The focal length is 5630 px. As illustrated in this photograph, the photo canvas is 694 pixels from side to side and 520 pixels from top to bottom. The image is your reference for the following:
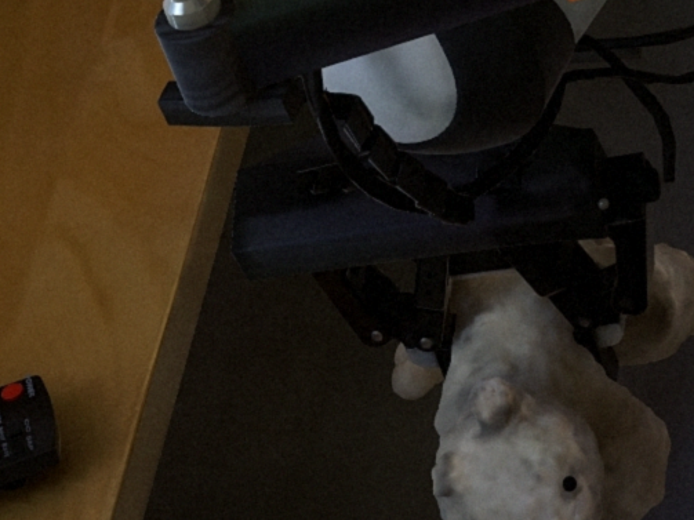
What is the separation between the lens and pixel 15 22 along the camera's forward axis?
2349mm

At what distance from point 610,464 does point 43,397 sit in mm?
226

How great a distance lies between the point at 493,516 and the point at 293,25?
54.7 centimetres

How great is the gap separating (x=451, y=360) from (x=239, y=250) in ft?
0.542

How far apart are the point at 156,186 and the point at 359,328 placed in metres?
0.111

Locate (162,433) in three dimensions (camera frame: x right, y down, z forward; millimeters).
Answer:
(-70, 66, 2146)

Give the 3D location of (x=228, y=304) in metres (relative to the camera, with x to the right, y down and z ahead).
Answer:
(-0.053, 0.020, 2.536)

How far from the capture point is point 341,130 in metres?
2.071

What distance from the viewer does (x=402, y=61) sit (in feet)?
6.239

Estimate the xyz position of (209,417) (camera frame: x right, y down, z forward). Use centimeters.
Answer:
(-6.1, 6.9, 247.9)

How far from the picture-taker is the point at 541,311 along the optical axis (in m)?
2.173

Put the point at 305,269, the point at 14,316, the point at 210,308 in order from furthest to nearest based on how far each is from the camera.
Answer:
the point at 210,308 → the point at 14,316 → the point at 305,269

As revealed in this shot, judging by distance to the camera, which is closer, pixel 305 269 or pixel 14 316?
pixel 305 269

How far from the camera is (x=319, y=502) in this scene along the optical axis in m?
2.414

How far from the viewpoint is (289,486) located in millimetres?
2428

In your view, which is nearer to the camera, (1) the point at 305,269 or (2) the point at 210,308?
(1) the point at 305,269

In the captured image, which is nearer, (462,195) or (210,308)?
(462,195)

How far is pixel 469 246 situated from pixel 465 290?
165mm

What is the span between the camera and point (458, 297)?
2.200 metres

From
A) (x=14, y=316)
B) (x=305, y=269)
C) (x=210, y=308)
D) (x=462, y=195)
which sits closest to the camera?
(x=462, y=195)

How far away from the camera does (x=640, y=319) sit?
7.199 feet

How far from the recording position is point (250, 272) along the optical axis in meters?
2.054

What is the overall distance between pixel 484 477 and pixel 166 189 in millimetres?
198
